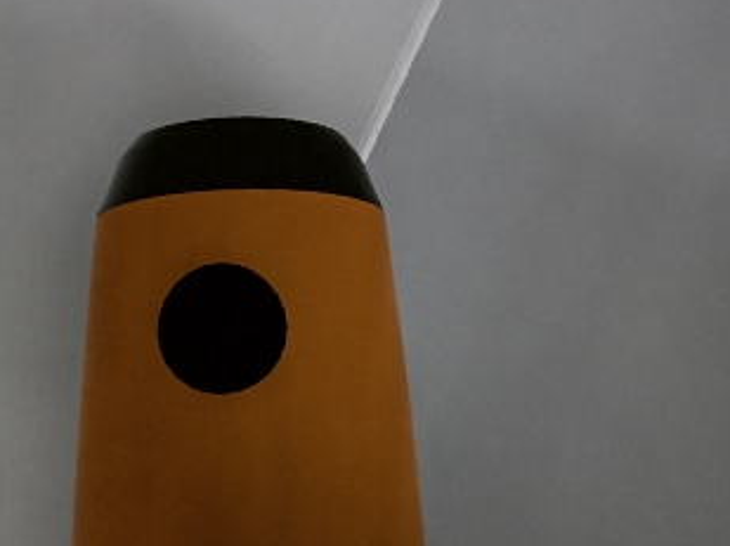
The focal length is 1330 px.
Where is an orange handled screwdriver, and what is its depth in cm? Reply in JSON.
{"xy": [178, 530], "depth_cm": 8.6}
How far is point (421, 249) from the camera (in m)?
0.282
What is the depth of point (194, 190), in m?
0.092
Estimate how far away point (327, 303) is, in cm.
9.1
